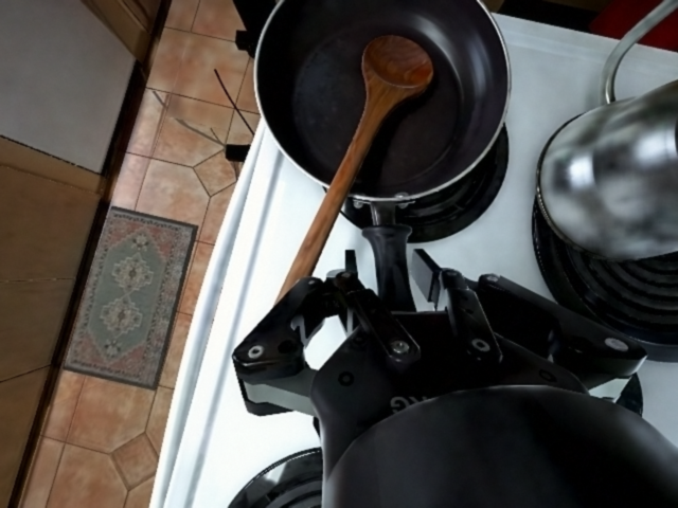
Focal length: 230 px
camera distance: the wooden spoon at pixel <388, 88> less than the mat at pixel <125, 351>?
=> yes
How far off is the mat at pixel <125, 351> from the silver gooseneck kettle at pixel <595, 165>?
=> approx. 1.615 metres
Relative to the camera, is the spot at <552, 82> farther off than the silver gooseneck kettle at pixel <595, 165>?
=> yes
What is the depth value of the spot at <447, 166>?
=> approx. 0.201 metres
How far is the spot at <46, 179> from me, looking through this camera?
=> approx. 0.885 metres
